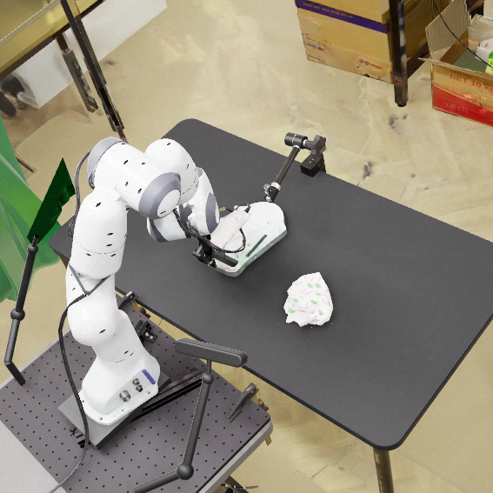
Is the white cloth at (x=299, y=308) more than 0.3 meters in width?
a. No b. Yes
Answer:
a. No
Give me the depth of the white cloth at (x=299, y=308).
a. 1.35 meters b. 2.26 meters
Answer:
b. 2.26 meters
